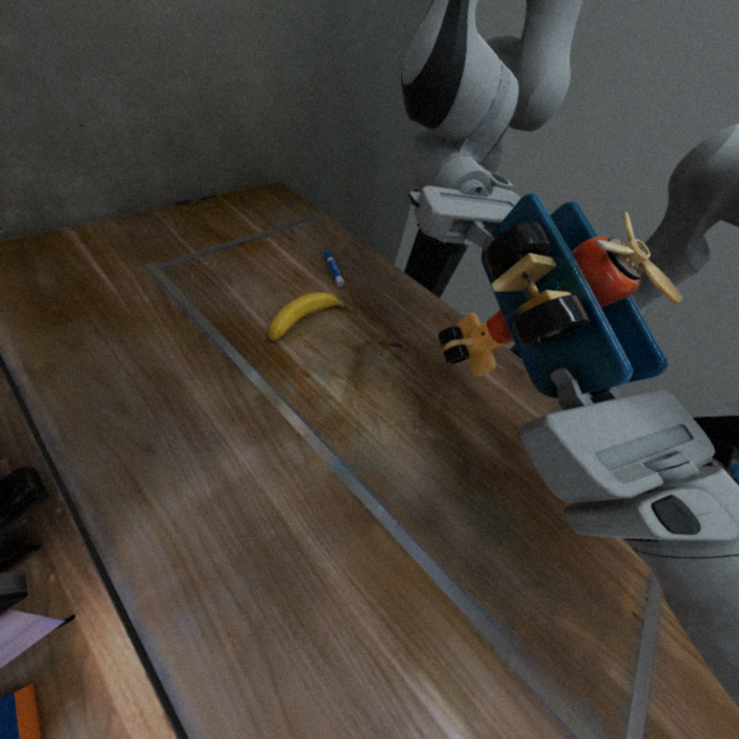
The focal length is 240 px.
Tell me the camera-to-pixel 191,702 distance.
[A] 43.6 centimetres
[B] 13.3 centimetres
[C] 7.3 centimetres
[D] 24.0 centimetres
D

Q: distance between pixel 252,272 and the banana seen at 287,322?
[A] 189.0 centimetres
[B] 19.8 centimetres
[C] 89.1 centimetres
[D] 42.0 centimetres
B

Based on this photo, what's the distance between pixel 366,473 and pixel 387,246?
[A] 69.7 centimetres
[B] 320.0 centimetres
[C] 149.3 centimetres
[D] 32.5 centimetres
C

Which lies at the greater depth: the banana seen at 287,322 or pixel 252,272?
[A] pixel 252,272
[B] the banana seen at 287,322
A

